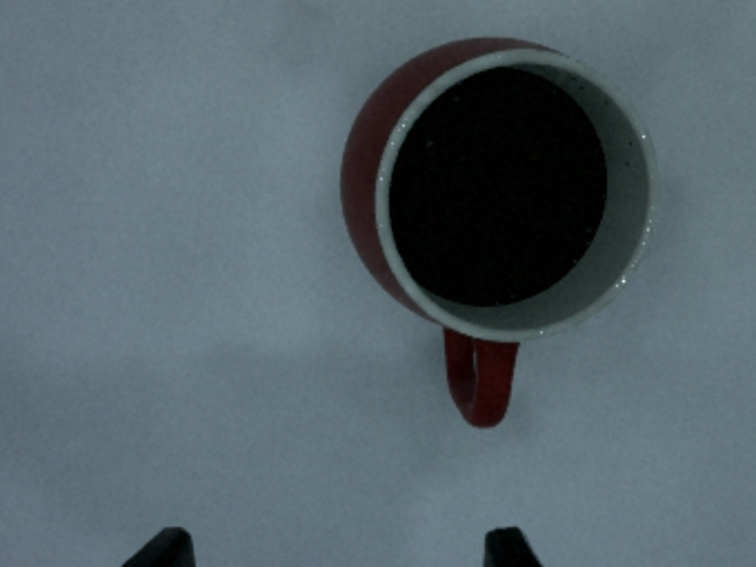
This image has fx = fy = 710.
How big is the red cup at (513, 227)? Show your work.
True span ~ 8.7 cm
Edge pixels: (369, 95), (602, 310)
Span in pixels = sqrt((602 - 369)**2 + (310 - 95)**2) = 317 px
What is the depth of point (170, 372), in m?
0.27
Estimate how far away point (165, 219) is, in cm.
26.0
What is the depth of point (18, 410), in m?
0.27
